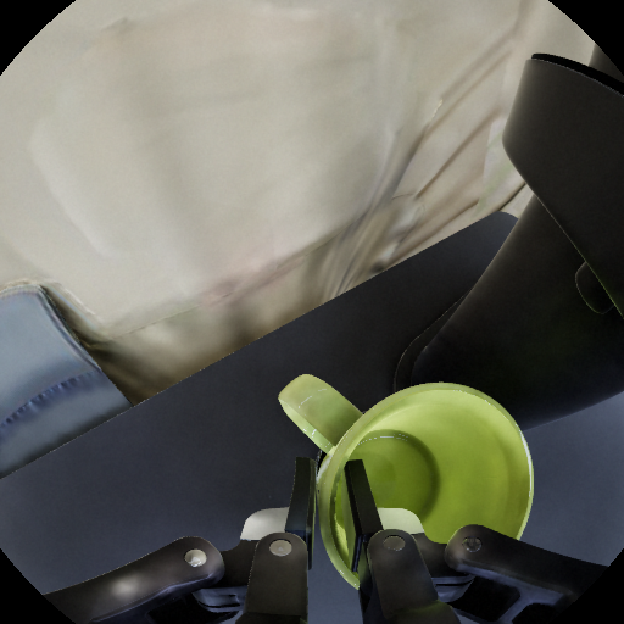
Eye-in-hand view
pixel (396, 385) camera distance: 210 millimeters
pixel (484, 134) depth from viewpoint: 393 millimeters
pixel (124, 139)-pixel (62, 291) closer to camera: pixel (124, 139)
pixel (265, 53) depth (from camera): 132 millimeters
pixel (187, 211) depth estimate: 217 millimeters
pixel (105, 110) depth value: 119 millimeters
